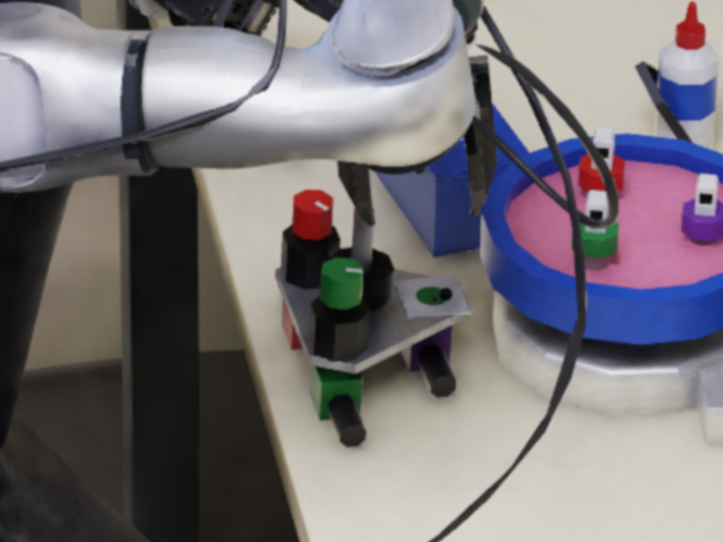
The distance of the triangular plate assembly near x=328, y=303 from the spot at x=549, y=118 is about 0.33 m.
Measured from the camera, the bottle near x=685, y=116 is 2.68 m away.
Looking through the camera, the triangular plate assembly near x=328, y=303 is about 2.45 m away.
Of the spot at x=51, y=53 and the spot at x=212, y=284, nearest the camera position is the spot at x=51, y=53.
